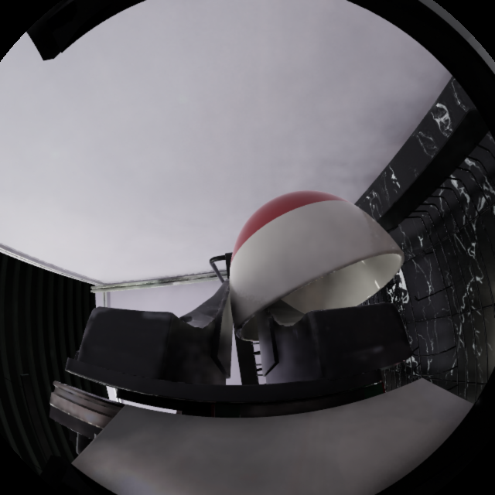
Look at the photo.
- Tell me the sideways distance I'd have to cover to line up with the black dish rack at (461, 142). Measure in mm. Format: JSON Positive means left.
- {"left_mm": -169}
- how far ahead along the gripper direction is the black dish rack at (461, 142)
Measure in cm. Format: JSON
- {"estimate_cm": 3.3}
